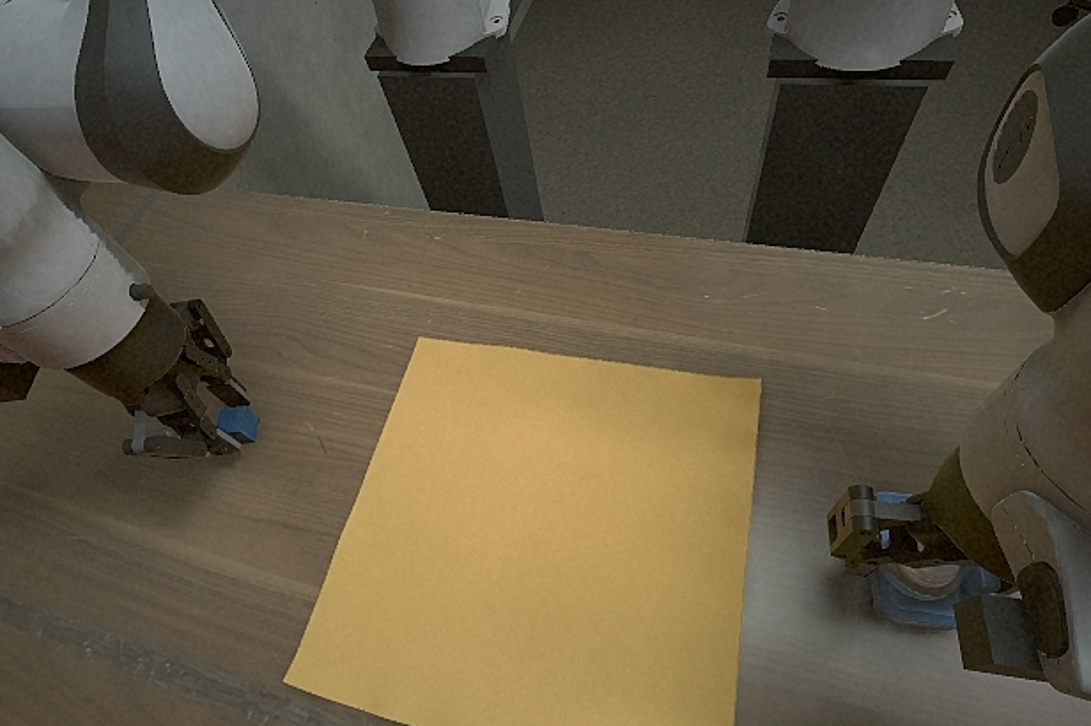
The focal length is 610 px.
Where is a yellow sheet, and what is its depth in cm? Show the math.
Location: (619, 599)
Opposite edges: (343, 529), (745, 579)
Size in pixels = sqrt((745 - 343)^2 + (579 - 529)^2) = 405 px
Actual size: about 30.2 cm
Depth = focal length * actual size / size in pixels = 610 * 30.2 / 405 = 45.5 cm
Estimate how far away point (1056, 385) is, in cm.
20.7
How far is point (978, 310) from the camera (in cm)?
48.5
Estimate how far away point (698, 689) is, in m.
0.389
